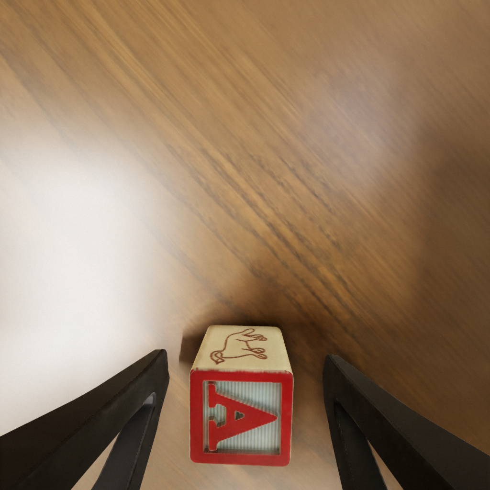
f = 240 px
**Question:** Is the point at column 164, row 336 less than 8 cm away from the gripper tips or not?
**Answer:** yes

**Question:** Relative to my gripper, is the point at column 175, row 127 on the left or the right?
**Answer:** left

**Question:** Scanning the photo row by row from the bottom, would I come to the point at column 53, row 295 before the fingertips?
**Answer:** no

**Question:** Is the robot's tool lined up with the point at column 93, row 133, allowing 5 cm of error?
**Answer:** no

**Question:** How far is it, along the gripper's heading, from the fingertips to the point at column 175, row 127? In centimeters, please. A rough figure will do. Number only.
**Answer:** 3

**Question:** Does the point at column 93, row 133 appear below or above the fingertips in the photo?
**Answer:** above

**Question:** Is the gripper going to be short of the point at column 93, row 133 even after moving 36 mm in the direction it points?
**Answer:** no

